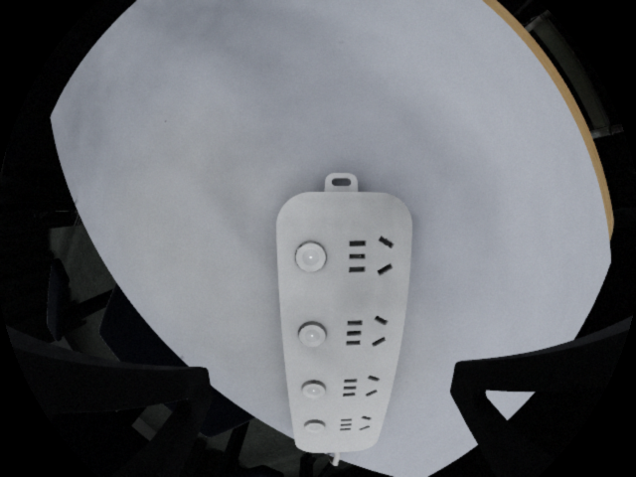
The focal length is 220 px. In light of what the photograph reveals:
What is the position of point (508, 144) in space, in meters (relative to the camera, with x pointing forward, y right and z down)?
(0.125, 0.156, -0.077)

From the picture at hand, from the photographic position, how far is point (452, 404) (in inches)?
6.07

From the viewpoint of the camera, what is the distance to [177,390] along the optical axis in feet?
0.142

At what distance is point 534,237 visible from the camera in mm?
134

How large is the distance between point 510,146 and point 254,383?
0.286 metres

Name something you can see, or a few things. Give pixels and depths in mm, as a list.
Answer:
- white power strip (358, 357): 112 mm

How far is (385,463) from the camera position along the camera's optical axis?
0.166m

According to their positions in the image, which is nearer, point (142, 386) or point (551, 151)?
point (142, 386)

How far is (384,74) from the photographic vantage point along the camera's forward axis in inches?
4.78

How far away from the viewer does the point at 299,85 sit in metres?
0.124

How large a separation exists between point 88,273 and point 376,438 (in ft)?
5.368

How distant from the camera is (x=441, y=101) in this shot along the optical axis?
12.3cm

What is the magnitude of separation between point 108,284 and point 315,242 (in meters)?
1.424

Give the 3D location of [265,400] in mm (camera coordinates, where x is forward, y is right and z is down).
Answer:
(153, -45, 139)

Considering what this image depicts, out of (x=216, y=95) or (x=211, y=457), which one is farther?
(x=211, y=457)

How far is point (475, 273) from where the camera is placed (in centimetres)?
13.8

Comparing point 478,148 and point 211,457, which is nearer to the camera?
point 478,148
